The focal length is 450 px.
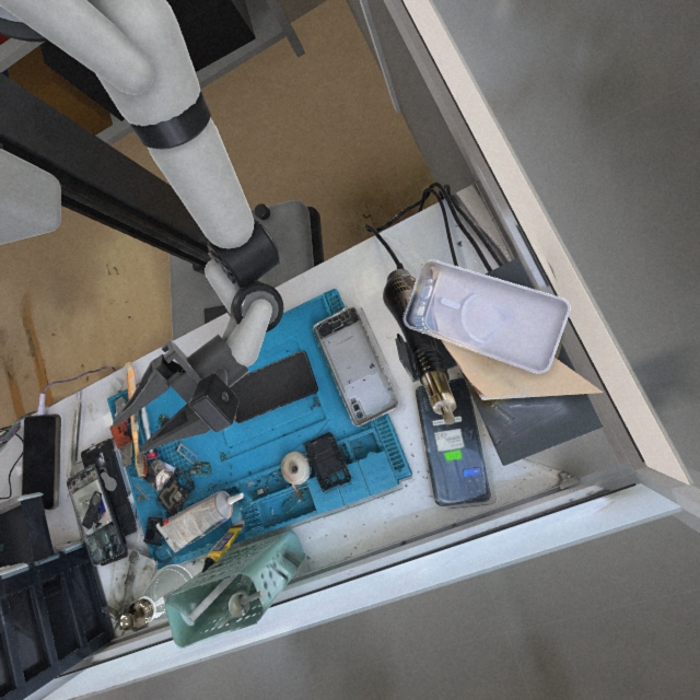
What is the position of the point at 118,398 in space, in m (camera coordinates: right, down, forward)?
(-0.407, 0.086, 0.791)

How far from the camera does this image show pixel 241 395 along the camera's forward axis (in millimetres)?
719

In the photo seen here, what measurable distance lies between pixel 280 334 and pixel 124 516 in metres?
0.41

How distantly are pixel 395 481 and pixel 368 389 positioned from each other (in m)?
0.14

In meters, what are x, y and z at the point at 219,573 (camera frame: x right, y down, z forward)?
(-0.168, 0.288, 0.579)

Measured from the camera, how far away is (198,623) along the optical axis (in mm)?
604

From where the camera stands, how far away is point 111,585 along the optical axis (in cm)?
75.7

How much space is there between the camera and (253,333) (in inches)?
19.37

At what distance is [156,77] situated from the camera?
0.32 m

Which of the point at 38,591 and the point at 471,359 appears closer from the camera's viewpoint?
the point at 471,359

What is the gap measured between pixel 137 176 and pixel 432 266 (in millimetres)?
730

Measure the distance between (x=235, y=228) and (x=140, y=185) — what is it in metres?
0.61

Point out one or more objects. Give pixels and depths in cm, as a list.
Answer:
- milky phone case [513, 310]: 44.4 cm
- flat beige sheet [494, 386]: 44.3 cm
- black heat gun [396, 293]: 56.0 cm
- grey phone back cover [356, 348]: 66.9 cm
- blue silicone repair mat [264, 508]: 69.2 cm

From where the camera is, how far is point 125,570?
0.75m

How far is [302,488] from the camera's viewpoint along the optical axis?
67.7cm

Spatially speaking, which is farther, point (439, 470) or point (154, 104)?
point (439, 470)

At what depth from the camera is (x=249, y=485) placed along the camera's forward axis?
0.70 m

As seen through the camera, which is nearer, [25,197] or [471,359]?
[471,359]
